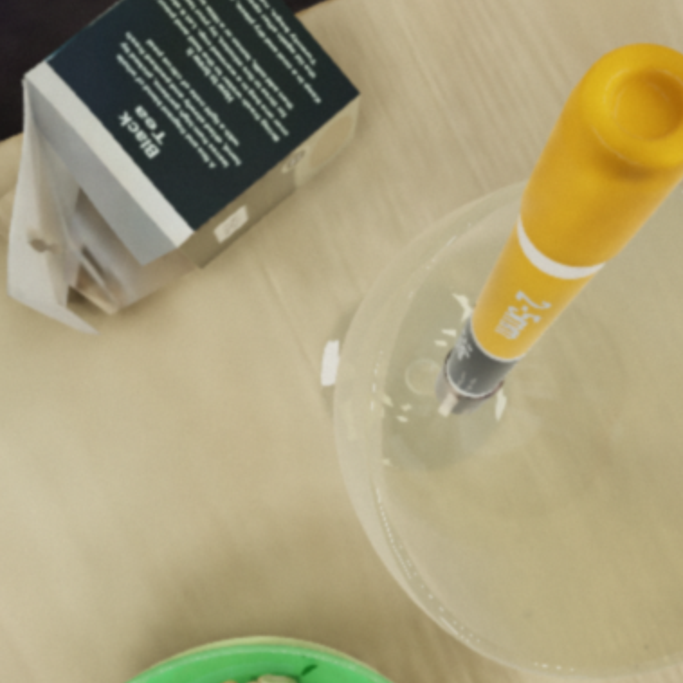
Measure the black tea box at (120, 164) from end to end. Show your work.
Physical size ≈ 12.0 cm
Edge pixels: (7, 259), (298, 19)
Size in pixels = √((298 − 7)² + (259 − 19)²) = 377 px
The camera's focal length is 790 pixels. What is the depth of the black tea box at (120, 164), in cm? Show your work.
Depth = focal length × physical size / size in pixels = 790 × 12.0 / 377 = 25.1 cm
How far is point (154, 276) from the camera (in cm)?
30.7
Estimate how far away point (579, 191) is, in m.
0.090
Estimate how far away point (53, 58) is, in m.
0.244
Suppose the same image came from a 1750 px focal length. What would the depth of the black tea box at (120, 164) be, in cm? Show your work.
Depth = focal length × physical size / size in pixels = 1750 × 12.0 / 377 = 55.7 cm
